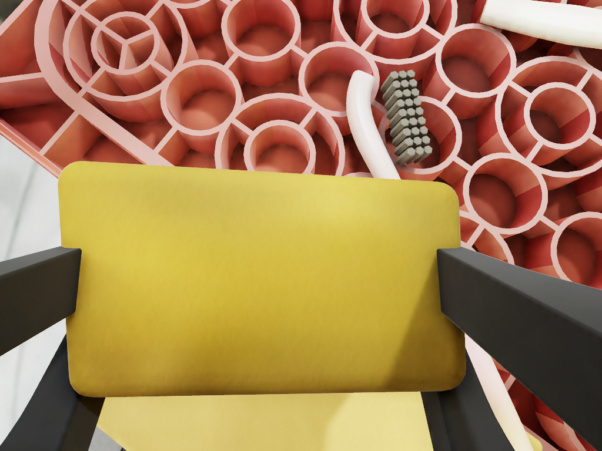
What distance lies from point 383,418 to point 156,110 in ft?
0.45

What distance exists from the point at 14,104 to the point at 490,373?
7.86 inches

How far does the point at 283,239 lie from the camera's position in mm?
72

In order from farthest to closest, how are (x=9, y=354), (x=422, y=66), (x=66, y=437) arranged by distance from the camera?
(x=9, y=354) > (x=422, y=66) > (x=66, y=437)

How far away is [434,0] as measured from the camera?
7.16 inches

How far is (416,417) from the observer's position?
129 mm

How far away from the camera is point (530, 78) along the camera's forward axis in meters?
0.18

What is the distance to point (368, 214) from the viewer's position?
73 mm

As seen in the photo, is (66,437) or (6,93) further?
(6,93)

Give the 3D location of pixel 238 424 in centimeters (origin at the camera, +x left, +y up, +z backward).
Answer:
(1.8, -5.7, -13.0)

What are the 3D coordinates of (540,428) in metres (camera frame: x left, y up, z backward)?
(-0.087, -0.074, -0.165)

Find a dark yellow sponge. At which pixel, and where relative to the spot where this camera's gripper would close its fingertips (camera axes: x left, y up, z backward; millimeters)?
(189,326), offset (11, -9, 23)

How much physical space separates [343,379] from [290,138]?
0.12m

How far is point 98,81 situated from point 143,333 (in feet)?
0.43

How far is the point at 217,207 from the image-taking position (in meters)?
0.07

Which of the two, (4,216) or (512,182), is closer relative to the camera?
(512,182)

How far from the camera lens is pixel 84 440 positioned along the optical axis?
7.5cm

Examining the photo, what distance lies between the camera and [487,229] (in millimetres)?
157
